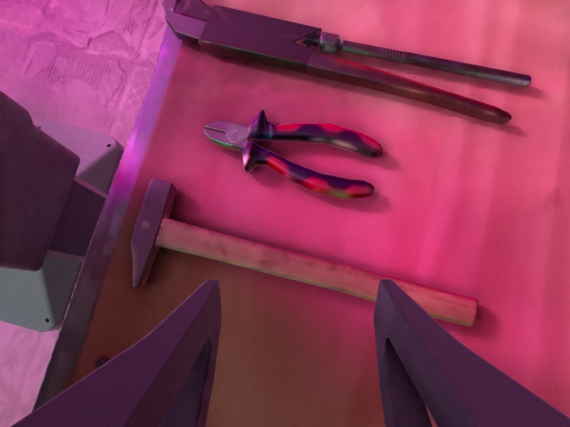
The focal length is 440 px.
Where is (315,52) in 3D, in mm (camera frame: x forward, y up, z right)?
(373, 137, 26)

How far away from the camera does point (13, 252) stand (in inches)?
20.03

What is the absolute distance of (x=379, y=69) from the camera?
36.9 centimetres

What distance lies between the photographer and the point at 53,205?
56.5 centimetres

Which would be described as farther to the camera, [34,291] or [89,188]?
[34,291]

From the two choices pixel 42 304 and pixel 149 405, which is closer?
pixel 149 405

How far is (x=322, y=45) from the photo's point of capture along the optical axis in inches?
14.82

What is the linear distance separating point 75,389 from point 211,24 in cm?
36.6

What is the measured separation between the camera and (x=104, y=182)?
104.7cm

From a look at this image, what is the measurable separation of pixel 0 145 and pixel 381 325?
47.1cm

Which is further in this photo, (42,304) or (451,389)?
(42,304)

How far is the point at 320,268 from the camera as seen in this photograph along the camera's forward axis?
33.7 centimetres

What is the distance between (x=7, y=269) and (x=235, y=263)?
2.694 ft

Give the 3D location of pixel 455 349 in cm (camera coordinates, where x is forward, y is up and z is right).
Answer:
(7.6, -2.4, 3.0)

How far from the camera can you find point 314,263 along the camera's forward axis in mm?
338

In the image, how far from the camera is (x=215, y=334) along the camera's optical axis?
4.46 inches

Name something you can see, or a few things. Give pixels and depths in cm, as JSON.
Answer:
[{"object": "pipe wrench", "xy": [236, 36], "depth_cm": 37.5}]
